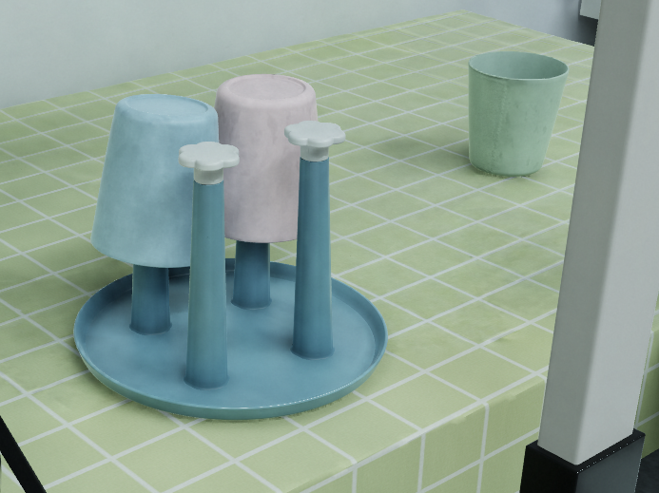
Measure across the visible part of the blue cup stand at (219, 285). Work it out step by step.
True span ≈ 14.7 cm
Opposite edges: (189, 144), (249, 419)
Span in pixels = √((249 − 189)² + (419 − 144)²) = 281 px
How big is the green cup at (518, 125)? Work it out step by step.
True span ≈ 10.4 cm
Opposite edges: (518, 51), (518, 176)
Span in pixels = 176 − 51 = 125 px
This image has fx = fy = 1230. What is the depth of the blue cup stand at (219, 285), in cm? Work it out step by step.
Depth = focal length × true span / span in pixels = 1230 × 14.7 / 281 = 64.3 cm
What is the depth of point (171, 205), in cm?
67.0
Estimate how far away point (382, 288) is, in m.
0.793
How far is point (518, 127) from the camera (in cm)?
93.5
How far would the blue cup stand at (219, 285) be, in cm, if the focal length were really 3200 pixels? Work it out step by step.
Depth = focal length × true span / span in pixels = 3200 × 14.7 / 281 = 167.4 cm
